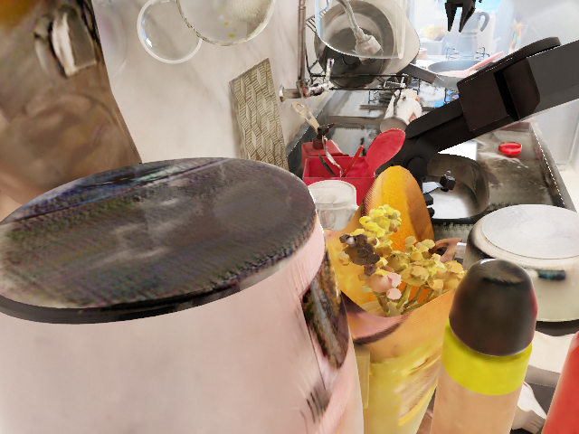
Prompt: For this image, determine the depth of point (76,374). Answer in cm.
Response: 24.6

Prompt: Estimate depth: the patterned board seen at (268,137). Answer in cm.
Response: 97.5

Prompt: Measure point (76,374) to the patterned board seen at (268,137), straight line. Answer in cm.
Response: 77.2

Prompt: Please tell me the depth of the wire dish rack seen at (400,88) as seen from the camera. Answer in cm.
Response: 117.4

Prompt: Distance from camera: which is greater, the red spatula seen at (491,59) or point (4,337)?
Response: red spatula seen at (491,59)

Prompt: Report the depth value at point (490,60). Answer in cm.
Response: 155.7

Prompt: How far from the camera would you say point (262,179) is, in cm?
Response: 35.5

